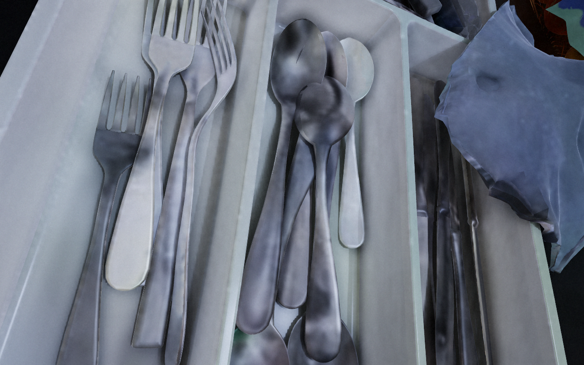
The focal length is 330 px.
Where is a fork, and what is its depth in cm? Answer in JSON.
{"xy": [135, 214], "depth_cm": 15.8}
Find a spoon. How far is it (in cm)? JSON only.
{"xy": [328, 106], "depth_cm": 20.1}
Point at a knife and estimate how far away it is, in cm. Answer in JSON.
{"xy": [442, 266], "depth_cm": 20.5}
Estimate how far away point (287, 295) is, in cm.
17.5
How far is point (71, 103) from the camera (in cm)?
16.1
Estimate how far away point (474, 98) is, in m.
0.20
